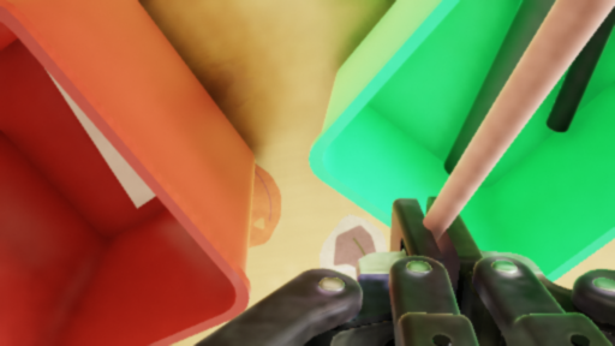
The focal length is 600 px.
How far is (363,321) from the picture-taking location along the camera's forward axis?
115 millimetres

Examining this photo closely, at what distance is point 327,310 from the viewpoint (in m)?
0.109

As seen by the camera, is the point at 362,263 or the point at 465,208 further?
the point at 465,208

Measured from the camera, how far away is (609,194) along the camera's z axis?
0.218 metres

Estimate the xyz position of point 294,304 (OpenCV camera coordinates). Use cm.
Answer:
(-0.2, 2.4, 11.0)

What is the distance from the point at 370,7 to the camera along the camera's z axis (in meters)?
0.250

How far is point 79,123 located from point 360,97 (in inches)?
6.39

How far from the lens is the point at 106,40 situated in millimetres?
212

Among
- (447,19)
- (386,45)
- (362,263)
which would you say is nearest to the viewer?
(362,263)

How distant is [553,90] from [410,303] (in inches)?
7.16

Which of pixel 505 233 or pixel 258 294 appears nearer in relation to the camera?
pixel 505 233

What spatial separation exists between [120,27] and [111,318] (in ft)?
0.417

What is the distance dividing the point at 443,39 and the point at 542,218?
0.276ft

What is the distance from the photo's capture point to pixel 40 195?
0.303 m

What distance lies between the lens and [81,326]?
0.906 feet

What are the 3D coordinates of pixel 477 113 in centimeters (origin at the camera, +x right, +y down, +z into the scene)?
(7.2, -2.5, 25.3)

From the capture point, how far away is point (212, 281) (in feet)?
0.785
